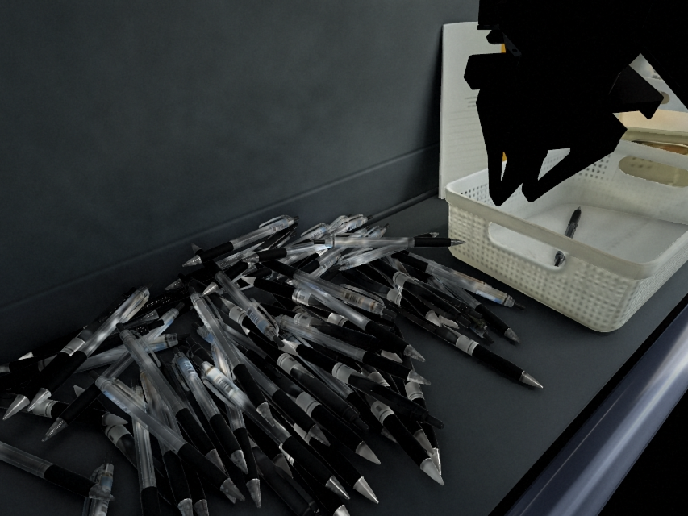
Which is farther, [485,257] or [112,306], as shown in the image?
[485,257]

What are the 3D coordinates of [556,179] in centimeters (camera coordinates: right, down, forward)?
(14.7, -5.5, 34.0)

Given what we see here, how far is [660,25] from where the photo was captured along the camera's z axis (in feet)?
0.579

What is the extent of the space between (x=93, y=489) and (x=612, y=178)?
58.1 cm

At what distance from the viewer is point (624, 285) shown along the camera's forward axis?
1.206ft

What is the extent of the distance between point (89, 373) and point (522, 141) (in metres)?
0.315

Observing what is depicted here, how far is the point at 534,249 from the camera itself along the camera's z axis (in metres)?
0.503

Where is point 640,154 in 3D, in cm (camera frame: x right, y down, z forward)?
(32.9, -11.5, 54.2)

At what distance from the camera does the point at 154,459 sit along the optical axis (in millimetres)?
296

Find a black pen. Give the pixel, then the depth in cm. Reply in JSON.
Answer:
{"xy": [456, 315], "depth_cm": 36.2}

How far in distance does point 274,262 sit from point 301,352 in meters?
0.080

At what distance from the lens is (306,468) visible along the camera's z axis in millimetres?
285

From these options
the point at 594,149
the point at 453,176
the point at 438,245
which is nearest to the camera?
the point at 594,149

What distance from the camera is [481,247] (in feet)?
1.513

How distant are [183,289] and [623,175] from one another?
49.3 cm

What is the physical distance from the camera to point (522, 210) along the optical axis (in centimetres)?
55.4

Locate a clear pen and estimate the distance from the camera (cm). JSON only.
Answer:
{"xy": [181, 493], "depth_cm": 27.3}

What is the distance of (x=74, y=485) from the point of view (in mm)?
279

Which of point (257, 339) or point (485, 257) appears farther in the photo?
point (485, 257)
